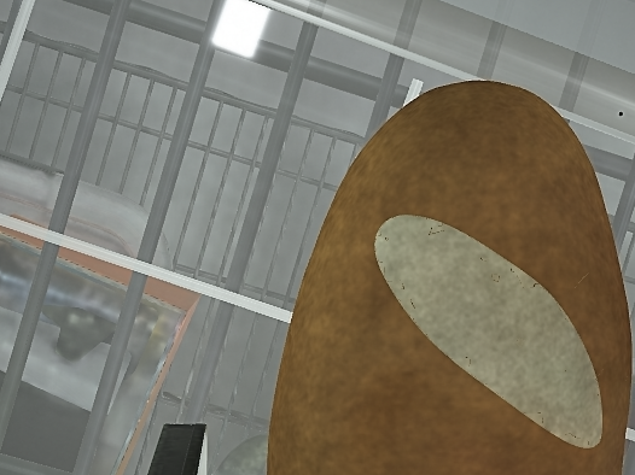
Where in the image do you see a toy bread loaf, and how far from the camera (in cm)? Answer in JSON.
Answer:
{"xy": [455, 383], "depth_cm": 14.4}

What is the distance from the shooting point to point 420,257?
0.147 metres

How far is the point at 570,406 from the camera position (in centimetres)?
14.8

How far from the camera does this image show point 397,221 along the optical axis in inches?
5.90

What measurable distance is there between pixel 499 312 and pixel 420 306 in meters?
0.012

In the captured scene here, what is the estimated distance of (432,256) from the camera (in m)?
0.146

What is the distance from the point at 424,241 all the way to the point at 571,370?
0.032 m

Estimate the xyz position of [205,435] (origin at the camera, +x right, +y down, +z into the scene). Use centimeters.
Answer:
(-1.8, 3.2, 14.7)

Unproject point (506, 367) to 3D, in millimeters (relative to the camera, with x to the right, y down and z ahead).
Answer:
(30, 20, 144)

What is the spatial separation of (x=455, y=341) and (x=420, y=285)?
0.010m

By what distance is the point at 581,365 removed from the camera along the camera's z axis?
14.9 centimetres

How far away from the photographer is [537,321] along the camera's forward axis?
14.5 centimetres

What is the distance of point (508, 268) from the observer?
145 millimetres

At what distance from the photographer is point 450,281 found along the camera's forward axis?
5.70 inches
